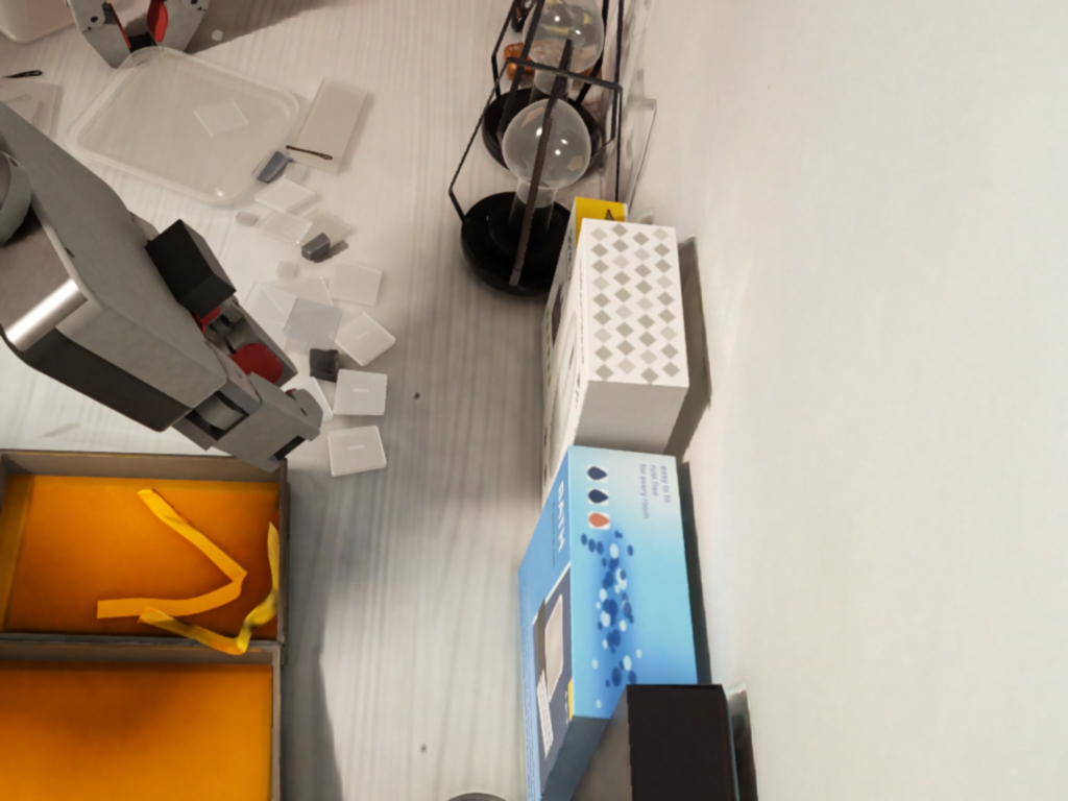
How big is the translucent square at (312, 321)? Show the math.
True size ≈ 3.5 cm
Edge pixels: (289, 315), (337, 329)
Size in the image = √((337 − 289)² + (329 − 315)²) = 50 px
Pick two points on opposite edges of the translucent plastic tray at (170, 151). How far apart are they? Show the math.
True size ≈ 14.5 cm
Edge pixels: (97, 92), (272, 156)
Size in the image = √((272 − 97)² + (156 − 92)²) = 186 px
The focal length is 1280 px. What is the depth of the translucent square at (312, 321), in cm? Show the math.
Distance = focal length × true size ÷ size in the image = 1280 × 3.5 ÷ 50 = 89.6 cm
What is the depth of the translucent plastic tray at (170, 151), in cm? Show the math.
Distance = focal length × true size ÷ size in the image = 1280 × 14.5 ÷ 186 = 99.8 cm
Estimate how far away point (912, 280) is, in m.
0.450
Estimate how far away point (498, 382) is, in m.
0.898
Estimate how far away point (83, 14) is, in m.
0.955
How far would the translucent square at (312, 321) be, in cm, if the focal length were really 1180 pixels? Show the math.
Distance = focal length × true size ÷ size in the image = 1180 × 3.5 ÷ 50 = 82.6 cm
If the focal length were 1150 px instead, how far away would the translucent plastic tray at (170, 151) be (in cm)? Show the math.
Distance = focal length × true size ÷ size in the image = 1150 × 14.5 ÷ 186 = 89.7 cm
